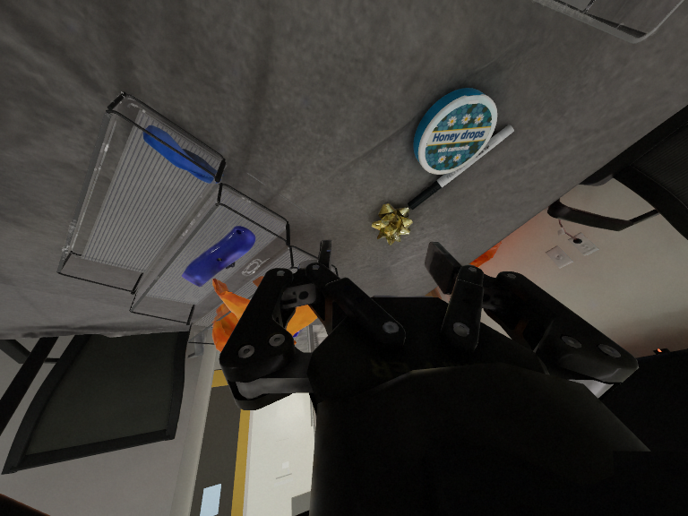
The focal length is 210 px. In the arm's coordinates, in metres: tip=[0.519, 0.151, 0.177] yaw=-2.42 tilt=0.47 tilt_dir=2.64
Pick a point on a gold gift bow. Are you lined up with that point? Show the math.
Gold gift bow: at (396, 225)
Where the gripper would land: (350, 166)
Offset right in the picture ≈ 0.071 m
Offset up in the picture ≈ -0.087 m
Picture right, in the arm's axes = (cos(yaw), sin(yaw)) = (cos(-2.42), sin(-2.42)) = (-0.751, -0.661)
Picture up, in the arm's axes = (-sin(yaw), cos(yaw)) = (0.661, -0.751)
Move = offset right * picture right + offset up * picture up = 0.071 * (-0.751, -0.661) + (-0.087) * (0.661, -0.751) = (-0.111, 0.018) m
New position = tip + move = (0.519, 0.151) + (-0.111, 0.018) = (0.408, 0.169) m
Length of the move = sqrt((-0.111)^2 + 0.018^2) = 0.112 m
Lined up (within 0.02 m)? 0.112 >= 0.02, so no
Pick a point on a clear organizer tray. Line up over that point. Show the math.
Clear organizer tray: at (150, 193)
Where the gripper would land: (350, 166)
Offset right in the picture ≈ -0.214 m
Offset up in the picture ≈ -0.012 m
Picture right, in the arm's axes = (cos(yaw), sin(yaw)) = (cos(-2.42), sin(-2.42)) = (-0.751, -0.661)
Picture up, in the arm's axes = (-sin(yaw), cos(yaw)) = (0.661, -0.751)
Move = offset right * picture right + offset up * picture up = -0.214 * (-0.751, -0.661) + (-0.012) * (0.661, -0.751) = (0.153, 0.150) m
New position = tip + move = (0.519, 0.151) + (0.153, 0.150) = (0.672, 0.301) m
Length of the move = sqrt(0.153^2 + 0.150^2) = 0.214 m
Already lined up (within 0.02 m)? 0.214 >= 0.02, so no
